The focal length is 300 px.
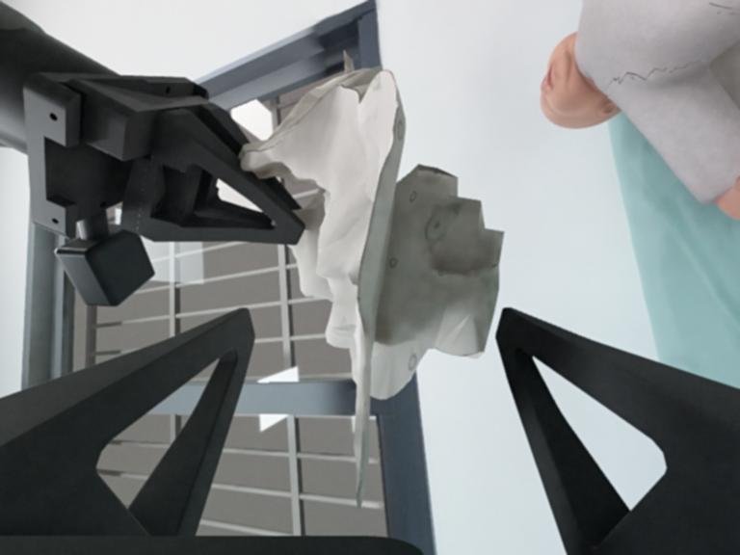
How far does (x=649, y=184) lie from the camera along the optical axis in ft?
1.265

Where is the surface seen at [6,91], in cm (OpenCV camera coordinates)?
(-14.9, -7.7, 12.4)

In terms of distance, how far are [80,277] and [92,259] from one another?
1.7 centimetres

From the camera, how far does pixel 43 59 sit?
0.419ft

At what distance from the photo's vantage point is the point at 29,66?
125mm

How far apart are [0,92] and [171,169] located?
65mm

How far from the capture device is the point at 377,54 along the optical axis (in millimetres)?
693

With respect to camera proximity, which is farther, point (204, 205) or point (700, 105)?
point (700, 105)

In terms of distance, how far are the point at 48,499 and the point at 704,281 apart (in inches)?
19.20

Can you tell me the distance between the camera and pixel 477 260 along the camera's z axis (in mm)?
164

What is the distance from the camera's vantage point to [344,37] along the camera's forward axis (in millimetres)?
779

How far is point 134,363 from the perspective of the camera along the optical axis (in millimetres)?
61

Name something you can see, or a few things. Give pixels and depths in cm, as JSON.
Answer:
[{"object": "crumpled white cloth", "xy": [381, 285], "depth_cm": 16.3}]

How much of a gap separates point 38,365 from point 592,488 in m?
1.594

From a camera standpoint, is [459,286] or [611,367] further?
[459,286]

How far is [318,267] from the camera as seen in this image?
0.445ft

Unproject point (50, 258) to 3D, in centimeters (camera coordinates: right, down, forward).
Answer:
(-119.9, -7.1, 113.3)

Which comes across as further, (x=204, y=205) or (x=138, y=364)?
(x=204, y=205)
